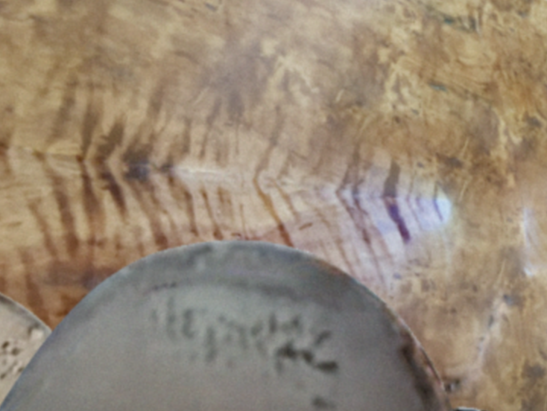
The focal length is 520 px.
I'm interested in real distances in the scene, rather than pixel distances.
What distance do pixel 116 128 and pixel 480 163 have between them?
1.031 ft

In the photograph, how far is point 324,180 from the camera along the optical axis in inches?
14.02

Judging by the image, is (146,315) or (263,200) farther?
(263,200)

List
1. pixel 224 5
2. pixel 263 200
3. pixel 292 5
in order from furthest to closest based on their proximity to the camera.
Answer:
pixel 292 5 > pixel 224 5 > pixel 263 200

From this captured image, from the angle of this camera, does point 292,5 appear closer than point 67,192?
No

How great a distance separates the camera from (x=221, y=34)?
1.135 feet

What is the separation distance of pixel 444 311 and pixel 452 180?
0.112 m

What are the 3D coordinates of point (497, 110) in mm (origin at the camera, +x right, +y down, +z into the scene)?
(215, -90, 487)

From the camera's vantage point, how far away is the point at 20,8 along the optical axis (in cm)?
28.4

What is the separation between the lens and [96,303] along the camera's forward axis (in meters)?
0.074

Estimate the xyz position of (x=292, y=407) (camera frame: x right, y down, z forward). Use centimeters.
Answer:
(0.3, 2.7, 6.7)

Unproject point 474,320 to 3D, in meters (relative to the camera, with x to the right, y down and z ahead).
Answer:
(0.158, 0.090, 0.394)

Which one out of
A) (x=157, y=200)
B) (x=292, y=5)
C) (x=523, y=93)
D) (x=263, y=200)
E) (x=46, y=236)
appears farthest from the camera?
(x=523, y=93)

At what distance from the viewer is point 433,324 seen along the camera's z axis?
37.1cm

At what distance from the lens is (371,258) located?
0.358m

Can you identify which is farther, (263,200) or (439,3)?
(439,3)

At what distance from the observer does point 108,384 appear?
0.070 meters

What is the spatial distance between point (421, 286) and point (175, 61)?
0.756ft

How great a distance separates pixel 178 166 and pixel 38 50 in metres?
0.093

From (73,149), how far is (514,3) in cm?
49.8

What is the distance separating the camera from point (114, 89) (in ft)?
0.978

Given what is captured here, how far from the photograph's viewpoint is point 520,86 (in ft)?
1.704

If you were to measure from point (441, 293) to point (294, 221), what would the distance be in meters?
0.136
